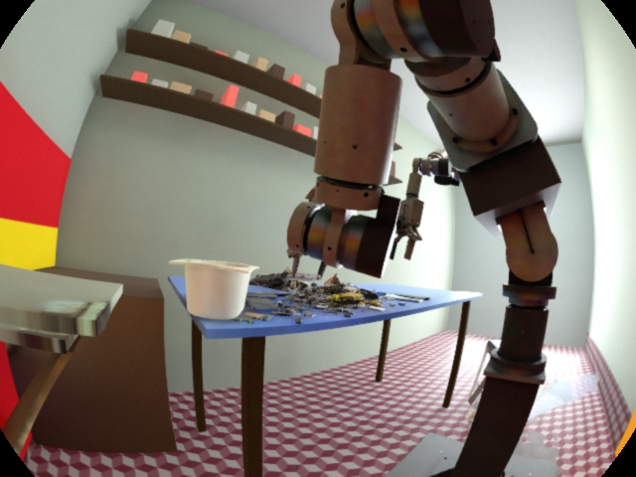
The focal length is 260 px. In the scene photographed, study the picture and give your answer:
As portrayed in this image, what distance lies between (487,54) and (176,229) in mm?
1462

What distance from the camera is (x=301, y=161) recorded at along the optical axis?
179.9 cm

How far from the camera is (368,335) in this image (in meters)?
2.240

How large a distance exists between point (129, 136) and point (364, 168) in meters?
1.442

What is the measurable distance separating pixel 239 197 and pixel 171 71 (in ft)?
3.186

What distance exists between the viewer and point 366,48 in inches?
9.41

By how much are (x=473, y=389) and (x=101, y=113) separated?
285.0cm

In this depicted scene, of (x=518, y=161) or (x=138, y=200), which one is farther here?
(x=138, y=200)

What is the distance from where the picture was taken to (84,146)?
90.3cm

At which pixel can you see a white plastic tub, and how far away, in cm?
[228, 293], 43.8 cm

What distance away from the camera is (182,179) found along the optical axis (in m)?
1.284

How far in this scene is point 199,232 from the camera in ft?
4.434

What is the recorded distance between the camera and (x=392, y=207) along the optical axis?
30.8cm

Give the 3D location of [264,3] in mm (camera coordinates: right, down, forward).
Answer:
(-387, -1709, 1269)

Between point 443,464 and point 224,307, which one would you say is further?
point 443,464

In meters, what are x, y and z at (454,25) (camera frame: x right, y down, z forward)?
(0.115, -0.180, 0.140)

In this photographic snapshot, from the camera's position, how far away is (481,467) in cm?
31.3

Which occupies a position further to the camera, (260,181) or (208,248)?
(260,181)
